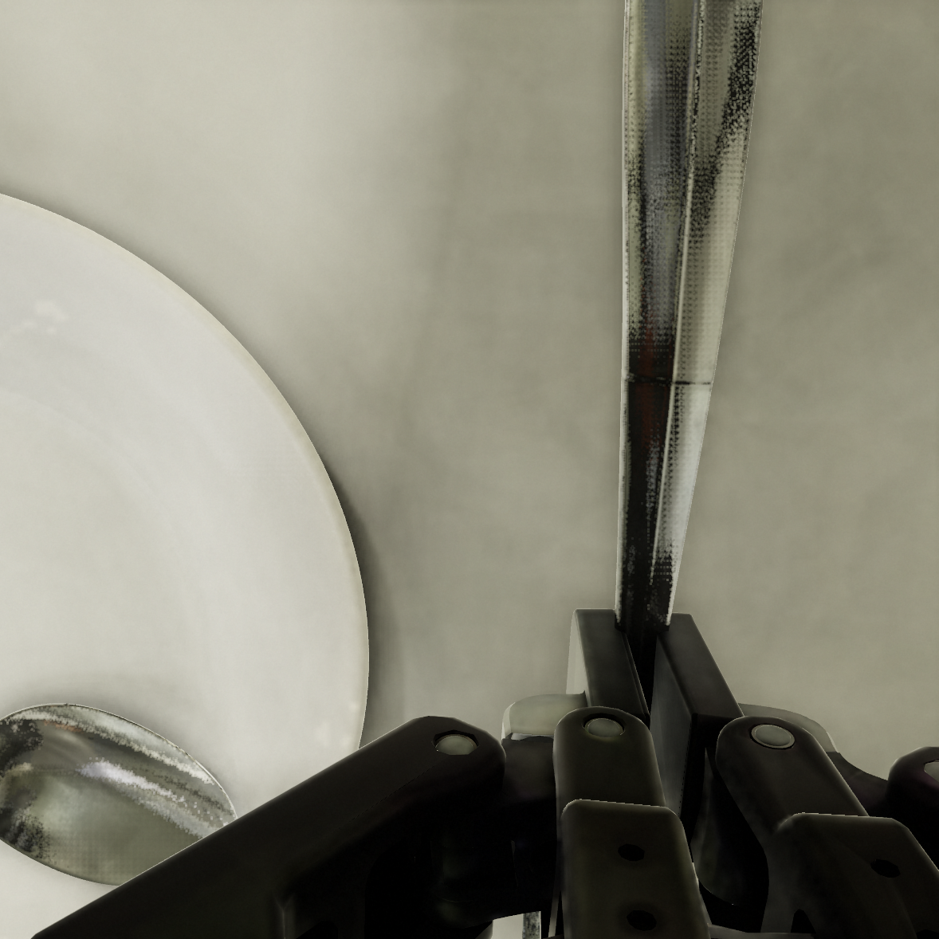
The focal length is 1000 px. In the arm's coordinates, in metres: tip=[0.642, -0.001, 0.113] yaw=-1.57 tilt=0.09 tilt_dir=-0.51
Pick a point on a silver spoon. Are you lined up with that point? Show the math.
Silver spoon: pixel (36, 763)
Spot straight below the gripper: (590, 597)
Error right in the image ≈ -0.112 m
Error up in the image ≈ -0.039 m
Image right, in the arm's axes = (cos(yaw), sin(yaw)) = (cos(-1.57), sin(-1.57)) = (0.001, -1.000)
Image up, in the arm's axes = (-sin(yaw), cos(yaw)) = (1.000, 0.001)
Move = error right * image right + error up * image up = -0.112 * (0.001, -1.000) + (-0.039) * (1.000, 0.001) = (-0.039, 0.112) m
Goal = tip + move = (0.642, -0.001) + (-0.039, 0.112) = (0.603, 0.111) m
Distance to move = sqrt((-0.039)^2 + 0.112^2) = 0.119 m
Lined up (within 0.02 m)? 0.119 >= 0.02, so no
